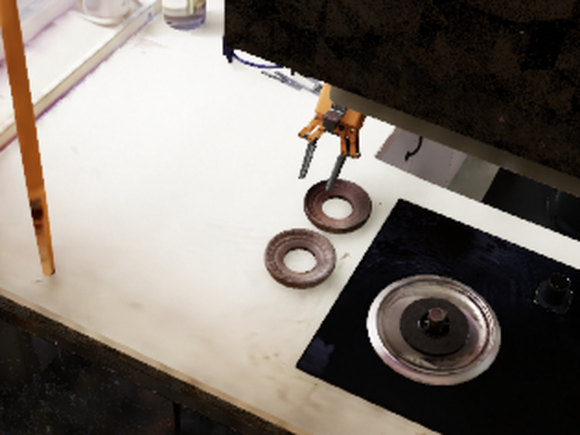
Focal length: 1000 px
Q1. How far into the scene is point column 286, row 89, counting from the camera?
Options: 0.28 metres | 1.98 metres | 0.54 metres | 1.03 metres
A1. 1.98 metres

Q2. Tell me if point column 389, row 404 is farther away than point column 321, row 161.
Options: Yes | No
A2. No

Q3. what is distance of point column 116, row 236 to the camera
Options: 1.71 metres | 2.58 metres | 1.13 metres | 3.88 metres
A3. 1.71 metres

Q4. What is the distance between the camera and point column 514, row 270?
Options: 1.08 metres | 1.69 metres
A4. 1.69 metres

